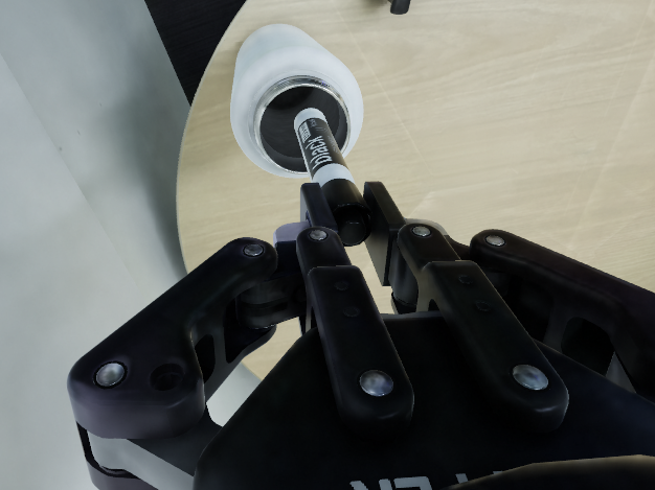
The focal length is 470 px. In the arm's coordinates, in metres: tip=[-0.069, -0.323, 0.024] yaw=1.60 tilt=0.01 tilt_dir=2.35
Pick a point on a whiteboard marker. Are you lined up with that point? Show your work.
Whiteboard marker: at (315, 153)
Where the gripper would land: (309, 133)
Gap right in the picture ≈ -0.005 m
Gap up in the picture ≈ 0.008 m, after correcting for the viewing angle (in raw pixels, the point is below the landing spot)
Picture right, in the arm's axes = (cos(yaw), sin(yaw)) = (cos(1.60), sin(1.60)) = (-0.029, 1.000)
Picture up, in the arm's axes = (-sin(yaw), cos(yaw)) = (-1.000, -0.029)
Move = gap right × picture right + gap up × picture up = -0.005 × (-0.029, 1.000) + 0.008 × (-1.000, -0.029) = (-0.008, -0.005) m
Target = tip + move = (-0.069, -0.323) + (-0.008, -0.005) = (-0.077, -0.328) m
Distance to move = √((-0.008)² + (-0.005)²) = 0.009 m
Lined up (within 0.02 m)? 0.009 < 0.02, so yes
